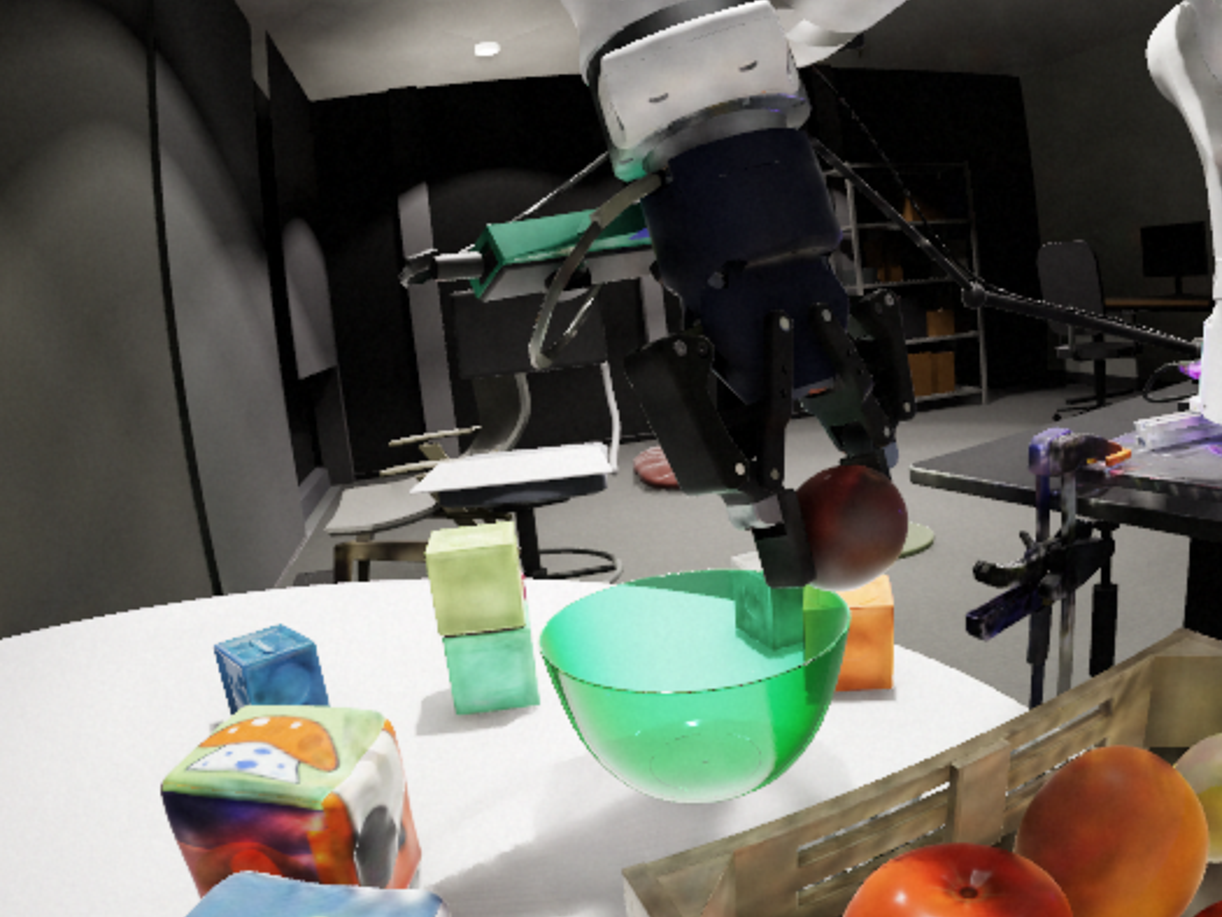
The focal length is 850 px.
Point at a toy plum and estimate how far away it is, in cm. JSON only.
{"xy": [848, 517], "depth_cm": 30.3}
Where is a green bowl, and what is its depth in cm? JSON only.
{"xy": [718, 655], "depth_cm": 46.6}
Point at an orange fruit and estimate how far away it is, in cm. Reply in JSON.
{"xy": [1123, 841], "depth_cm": 20.5}
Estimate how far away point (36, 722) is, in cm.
50.4
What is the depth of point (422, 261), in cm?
34.8
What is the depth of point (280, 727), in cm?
32.3
